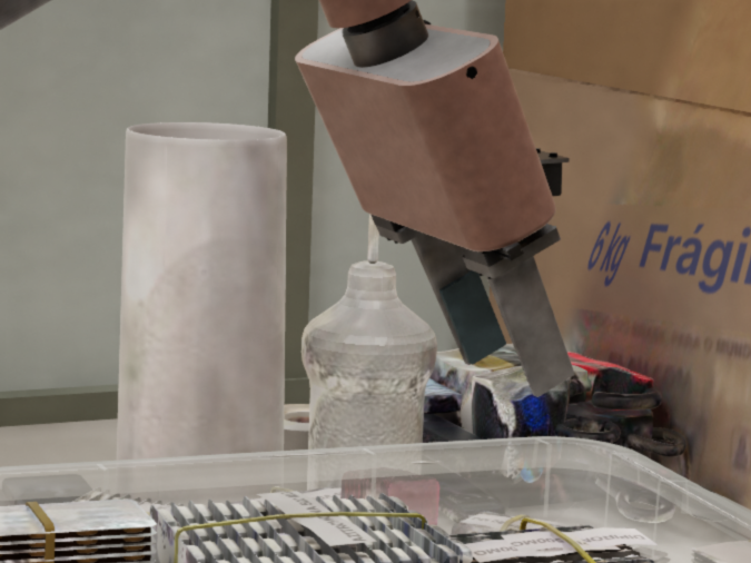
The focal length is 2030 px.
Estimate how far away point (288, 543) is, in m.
0.832
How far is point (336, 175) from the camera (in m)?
1.484
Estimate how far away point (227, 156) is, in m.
1.101
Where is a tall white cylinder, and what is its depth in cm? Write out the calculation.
Pixel: (200, 250)
Edge pixels: (121, 291), (284, 292)
Size in the image = sqrt((284 - 121)^2 + (292 - 291)^2) = 163 px
Actual size: about 9.1 cm
Depth = focal length * actual size / size in the image = 2030 * 9.1 / 163 = 113.3 cm
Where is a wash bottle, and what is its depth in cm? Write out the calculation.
Pixel: (357, 373)
Edge pixels: (307, 373), (434, 366)
Size in the image = sqrt((434 - 307)^2 + (373 - 366)^2) = 127 px
Actual size: about 7.4 cm
Depth = focal length * actual size / size in the image = 2030 * 7.4 / 127 = 118.3 cm
